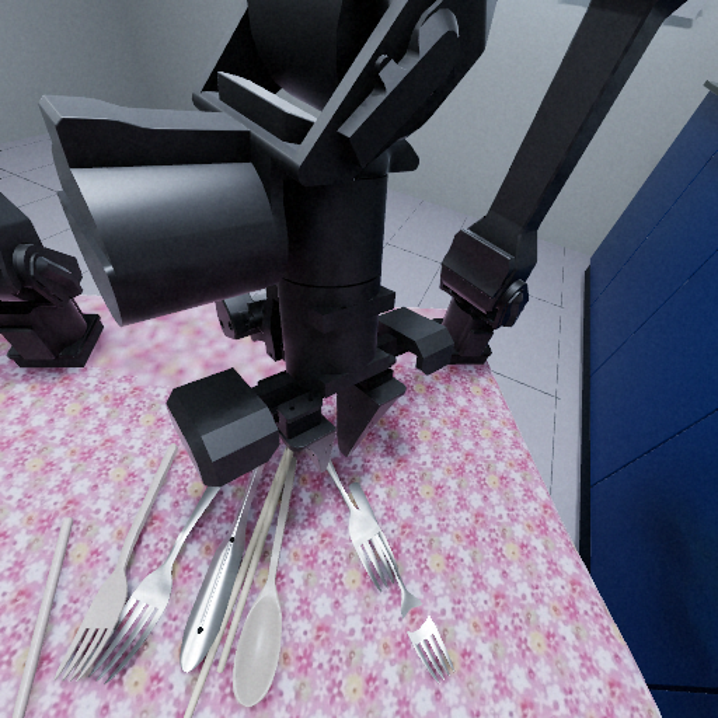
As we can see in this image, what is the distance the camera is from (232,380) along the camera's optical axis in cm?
19.3

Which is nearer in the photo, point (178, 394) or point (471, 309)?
point (178, 394)

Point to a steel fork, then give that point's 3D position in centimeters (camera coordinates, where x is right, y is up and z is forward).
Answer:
[359, 525], at (0.1, -14.2, 29.8)

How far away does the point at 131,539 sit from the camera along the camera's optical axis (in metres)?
0.26

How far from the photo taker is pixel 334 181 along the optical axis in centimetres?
11.7

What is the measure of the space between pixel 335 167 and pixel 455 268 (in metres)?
0.26

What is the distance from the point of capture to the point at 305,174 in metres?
0.11

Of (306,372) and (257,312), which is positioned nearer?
(306,372)

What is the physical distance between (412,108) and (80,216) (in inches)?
4.44

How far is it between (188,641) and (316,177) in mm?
291

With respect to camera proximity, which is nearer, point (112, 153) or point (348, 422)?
point (112, 153)

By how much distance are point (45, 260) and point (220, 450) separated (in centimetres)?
26.7

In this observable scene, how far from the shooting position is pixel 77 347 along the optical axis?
0.36 m

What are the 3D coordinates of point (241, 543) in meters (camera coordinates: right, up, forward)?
(-0.094, -0.148, 0.279)

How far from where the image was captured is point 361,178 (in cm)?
14.7

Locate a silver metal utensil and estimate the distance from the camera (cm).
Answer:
(202, 624), 23.7 cm

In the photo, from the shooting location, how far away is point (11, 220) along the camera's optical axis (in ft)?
0.89

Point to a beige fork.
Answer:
(110, 592)

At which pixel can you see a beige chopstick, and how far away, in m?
[42, 613], 0.235 m

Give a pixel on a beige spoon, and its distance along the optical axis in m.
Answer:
[260,655], 0.237 m

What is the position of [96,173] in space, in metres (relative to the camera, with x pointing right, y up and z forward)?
(-0.073, 0.051, 0.096)

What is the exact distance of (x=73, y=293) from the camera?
12.95 inches
